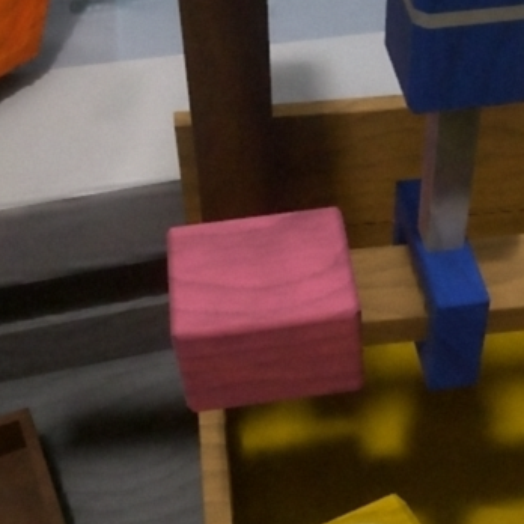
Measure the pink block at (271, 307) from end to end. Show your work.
True size ≈ 2.8 cm
Opposite edges: (170, 321), (357, 296)
Apparent size = sqrt((357 - 170)^2 + (321 - 296)^2) = 189 px
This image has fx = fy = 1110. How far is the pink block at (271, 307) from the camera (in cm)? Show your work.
Distance from the camera = focal length * true size / apparent size = 1110 * 2.8 / 189 = 16.4 cm
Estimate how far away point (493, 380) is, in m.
0.276
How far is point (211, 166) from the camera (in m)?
0.226
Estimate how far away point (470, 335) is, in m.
0.166
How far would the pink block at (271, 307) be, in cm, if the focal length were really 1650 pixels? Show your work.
Distance from the camera = focal length * true size / apparent size = 1650 * 2.8 / 189 = 24.4 cm
